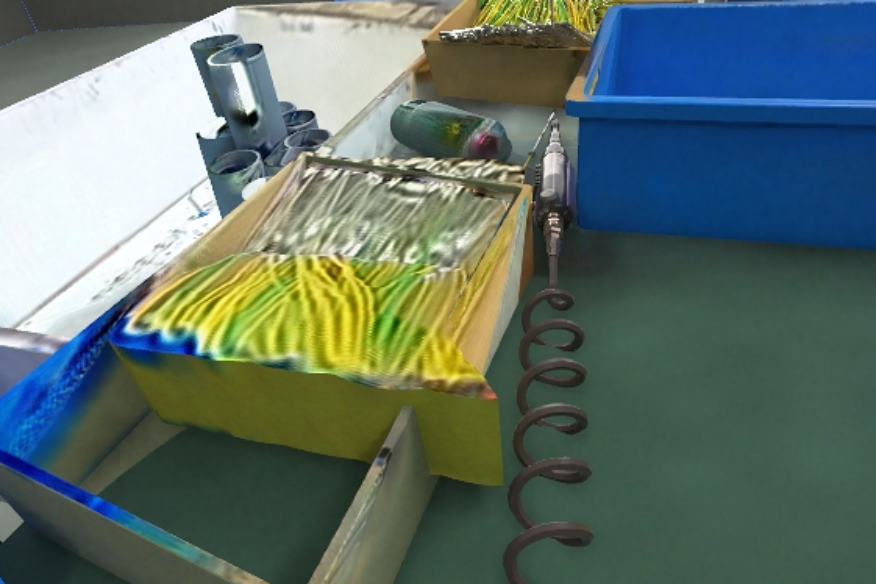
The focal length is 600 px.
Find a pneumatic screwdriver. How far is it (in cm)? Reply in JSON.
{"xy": [553, 222], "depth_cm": 59.6}
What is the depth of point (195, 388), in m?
0.407
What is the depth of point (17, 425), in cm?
38.4
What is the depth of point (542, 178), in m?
0.659
